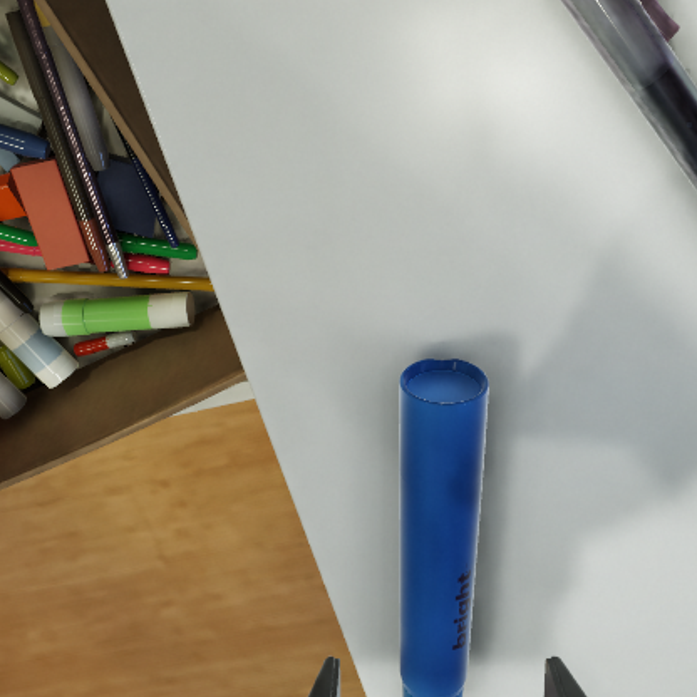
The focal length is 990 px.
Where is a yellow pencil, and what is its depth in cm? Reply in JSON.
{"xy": [191, 280], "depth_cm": 51.0}
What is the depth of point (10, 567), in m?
1.273
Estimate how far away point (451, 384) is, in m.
0.227
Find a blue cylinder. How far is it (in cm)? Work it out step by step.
Pixel: (433, 525)
Edge pixels: (399, 531), (479, 531)
Span in the image = 479 - 399 = 80 px
True span ~ 2.0 cm
Depth = focal length * true span / span in the image = 990 * 2.0 / 80 = 24.8 cm
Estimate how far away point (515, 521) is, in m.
0.258
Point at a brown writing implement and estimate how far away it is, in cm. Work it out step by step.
Pixel: (91, 237)
Edge pixels: (12, 11), (105, 271)
Span in the image = sqrt((105 - 12)**2 + (271 - 11)**2) = 276 px
True span ~ 12.3 cm
Depth = focal length * true span / span in the image = 990 * 12.3 / 276 = 44.1 cm
